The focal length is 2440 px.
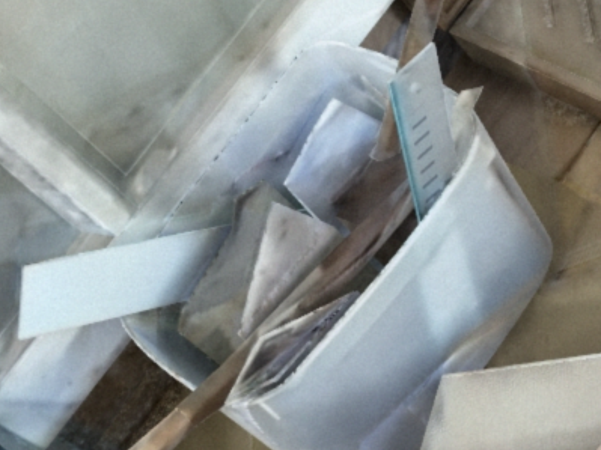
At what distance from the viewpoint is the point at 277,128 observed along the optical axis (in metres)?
1.19

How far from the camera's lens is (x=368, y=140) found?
118.8 cm

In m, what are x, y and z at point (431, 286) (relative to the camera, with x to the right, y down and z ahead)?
(0.060, 0.028, 1.109)

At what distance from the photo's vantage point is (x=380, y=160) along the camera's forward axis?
118.2 cm

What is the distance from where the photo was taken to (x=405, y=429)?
1147 mm

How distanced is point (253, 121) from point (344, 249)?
0.295 feet

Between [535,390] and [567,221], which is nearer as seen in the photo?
[535,390]

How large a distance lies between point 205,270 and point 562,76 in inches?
8.15

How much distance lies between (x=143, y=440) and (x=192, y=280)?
128mm

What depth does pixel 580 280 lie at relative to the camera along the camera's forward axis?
1.18m

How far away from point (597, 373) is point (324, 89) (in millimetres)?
211

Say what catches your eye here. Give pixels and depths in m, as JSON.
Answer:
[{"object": "white tub", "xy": [401, 337], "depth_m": 1.111}, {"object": "ruler", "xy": [413, 89], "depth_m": 1.035}, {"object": "white strip", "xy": [51, 280], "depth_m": 1.107}]

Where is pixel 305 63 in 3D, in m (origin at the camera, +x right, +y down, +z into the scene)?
(0.002, -0.078, 1.182)

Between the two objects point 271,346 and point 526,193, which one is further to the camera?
point 526,193

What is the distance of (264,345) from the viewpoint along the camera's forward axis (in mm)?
1088

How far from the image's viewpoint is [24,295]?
3.611 feet

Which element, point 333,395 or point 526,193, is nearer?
point 333,395

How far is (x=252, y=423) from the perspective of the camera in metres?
1.10
